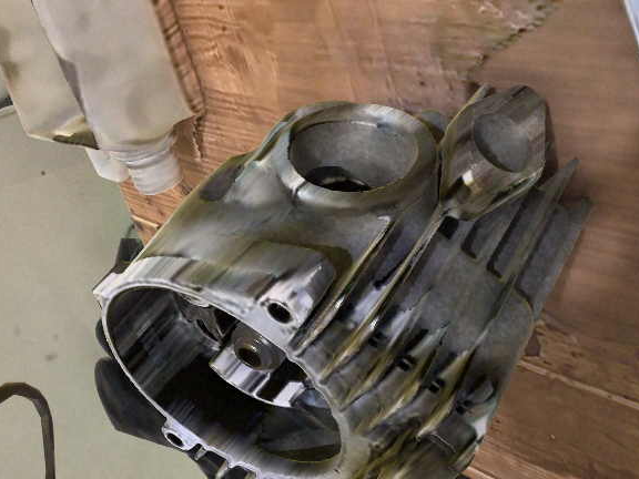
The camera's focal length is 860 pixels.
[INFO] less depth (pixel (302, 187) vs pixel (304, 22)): pixel (302, 187)
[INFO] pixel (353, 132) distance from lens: 28 cm
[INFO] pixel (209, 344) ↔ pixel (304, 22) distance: 14 cm
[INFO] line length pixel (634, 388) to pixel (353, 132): 16 cm
